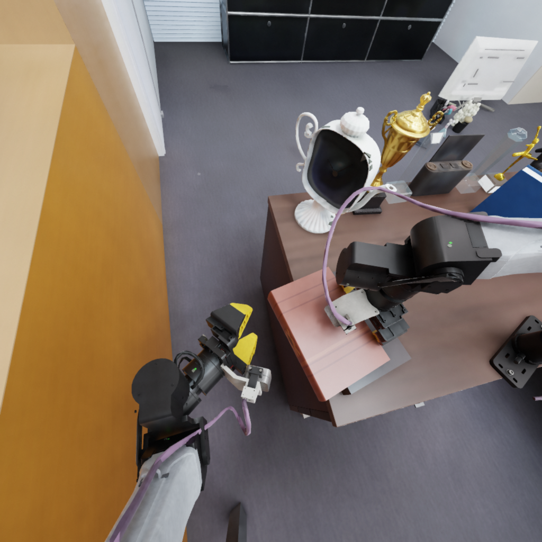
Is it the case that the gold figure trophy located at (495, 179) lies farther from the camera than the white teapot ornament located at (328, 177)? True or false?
True

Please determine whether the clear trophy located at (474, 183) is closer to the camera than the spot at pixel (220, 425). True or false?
True

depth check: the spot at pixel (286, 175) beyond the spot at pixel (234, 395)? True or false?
True

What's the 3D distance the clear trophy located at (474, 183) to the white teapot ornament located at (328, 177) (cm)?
56.5

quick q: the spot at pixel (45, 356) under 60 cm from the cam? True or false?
True

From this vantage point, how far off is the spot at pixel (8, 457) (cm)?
27.5

